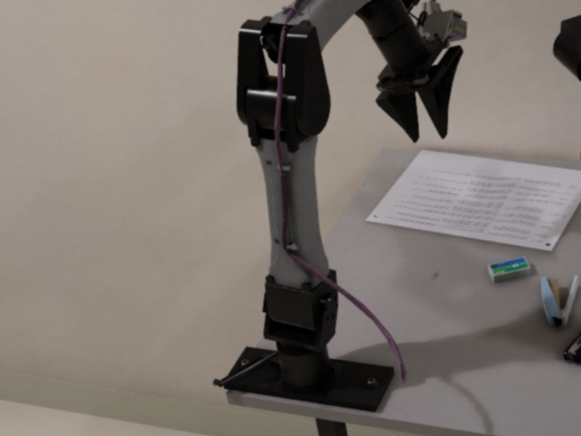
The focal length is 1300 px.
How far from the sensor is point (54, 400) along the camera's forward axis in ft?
9.39

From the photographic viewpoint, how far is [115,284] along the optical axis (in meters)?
2.57

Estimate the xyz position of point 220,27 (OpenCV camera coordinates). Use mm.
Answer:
(-115, -312, 2120)

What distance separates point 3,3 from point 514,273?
1.05m

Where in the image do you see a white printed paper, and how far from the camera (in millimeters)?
(495, 188), 1966 millimeters

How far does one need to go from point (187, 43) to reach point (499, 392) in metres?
0.88

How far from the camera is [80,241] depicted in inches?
100.12

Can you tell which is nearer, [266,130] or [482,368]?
[266,130]

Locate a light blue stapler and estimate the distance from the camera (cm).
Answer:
(560, 320), 166.5 cm

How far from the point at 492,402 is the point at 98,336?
127.7 centimetres

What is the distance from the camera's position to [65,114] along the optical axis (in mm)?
2368

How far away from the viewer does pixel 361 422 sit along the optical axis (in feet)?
5.28

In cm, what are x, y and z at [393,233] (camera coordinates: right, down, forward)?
(15.2, 2.2, 191.6)

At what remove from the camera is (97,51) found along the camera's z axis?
2252 mm

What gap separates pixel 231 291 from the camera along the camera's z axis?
245.8 centimetres

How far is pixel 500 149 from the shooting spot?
6.697ft

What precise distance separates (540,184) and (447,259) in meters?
0.22
